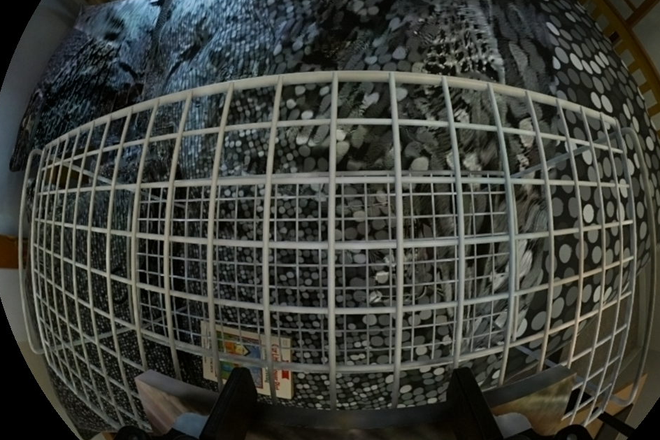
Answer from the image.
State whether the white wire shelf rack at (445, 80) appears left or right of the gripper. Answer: right
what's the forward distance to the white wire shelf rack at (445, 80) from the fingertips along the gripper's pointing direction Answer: 4.1 cm
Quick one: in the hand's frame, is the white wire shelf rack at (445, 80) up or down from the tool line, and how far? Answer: up by 12.8 cm
